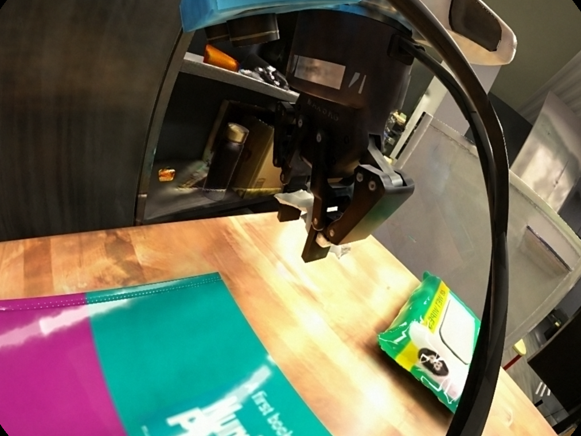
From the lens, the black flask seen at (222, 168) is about 0.664 m away.
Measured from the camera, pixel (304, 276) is 0.266 m away.
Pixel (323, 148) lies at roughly 0.141 m from the camera.
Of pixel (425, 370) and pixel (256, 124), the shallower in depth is pixel (425, 370).
